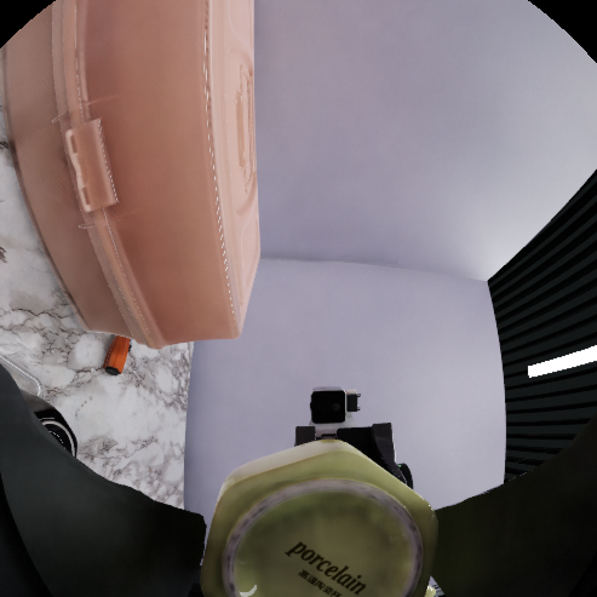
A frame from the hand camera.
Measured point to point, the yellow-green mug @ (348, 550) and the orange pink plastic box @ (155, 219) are 224 mm apart.
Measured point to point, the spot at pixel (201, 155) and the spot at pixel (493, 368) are 933 mm apart.
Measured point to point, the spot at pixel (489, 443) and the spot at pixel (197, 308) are 882 mm apart.
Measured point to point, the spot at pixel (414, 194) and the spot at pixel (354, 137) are 201 mm apart.
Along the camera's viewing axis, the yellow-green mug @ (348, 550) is 44 mm out.
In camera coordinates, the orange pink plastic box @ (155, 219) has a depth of 188 mm.
